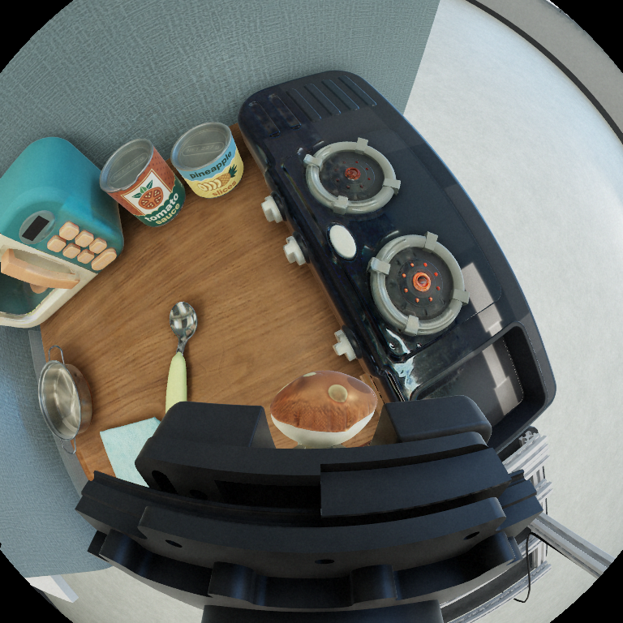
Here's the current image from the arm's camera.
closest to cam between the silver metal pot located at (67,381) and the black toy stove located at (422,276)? The black toy stove.
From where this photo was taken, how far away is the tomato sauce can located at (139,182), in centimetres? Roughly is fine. 19 centimetres.
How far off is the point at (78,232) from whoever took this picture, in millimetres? 179 millimetres.
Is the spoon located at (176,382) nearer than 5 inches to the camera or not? No.
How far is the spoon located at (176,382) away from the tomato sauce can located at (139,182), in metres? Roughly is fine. 0.19 metres.
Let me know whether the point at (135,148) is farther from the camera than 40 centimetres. No.
